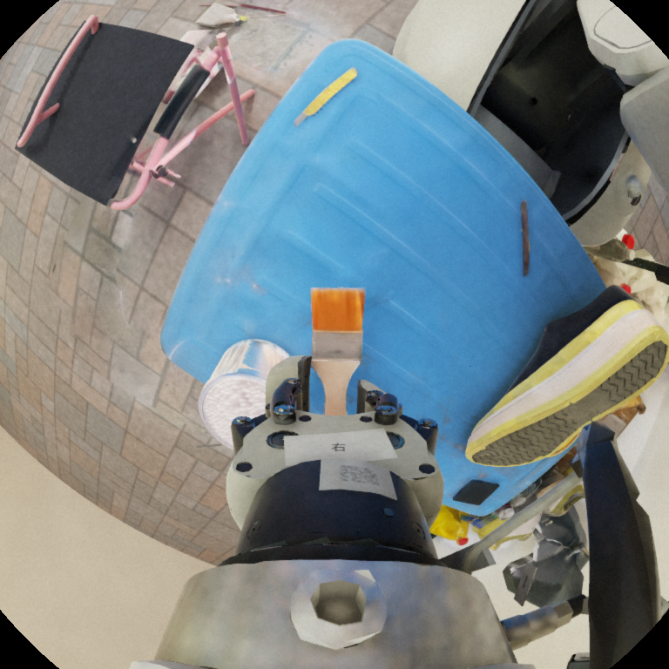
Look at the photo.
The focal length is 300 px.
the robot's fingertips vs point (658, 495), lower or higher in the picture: higher
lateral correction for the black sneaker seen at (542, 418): right
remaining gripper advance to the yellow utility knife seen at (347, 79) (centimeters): 3.5
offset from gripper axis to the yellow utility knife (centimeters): right 1.0 / up 25.2
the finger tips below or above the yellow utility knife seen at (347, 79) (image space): below
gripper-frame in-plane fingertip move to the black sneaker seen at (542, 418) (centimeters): right 19.5 / down 4.5
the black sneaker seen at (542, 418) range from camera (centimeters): 22.6
